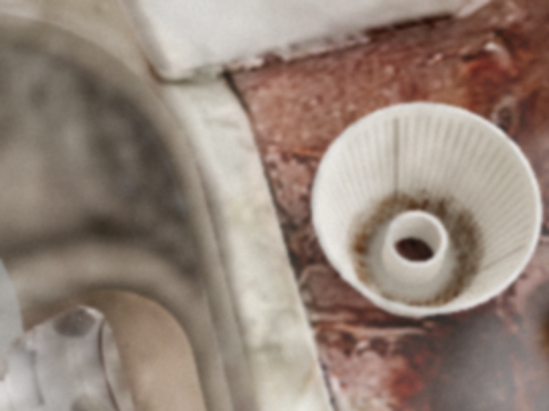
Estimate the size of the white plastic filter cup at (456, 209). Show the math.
True size ≈ 6.2 cm
Edges: (311, 209), (540, 209)
Size in the image = 540 − 311 = 229 px
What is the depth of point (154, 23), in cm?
26.0
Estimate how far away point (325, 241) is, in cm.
22.2
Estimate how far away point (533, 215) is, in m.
0.227
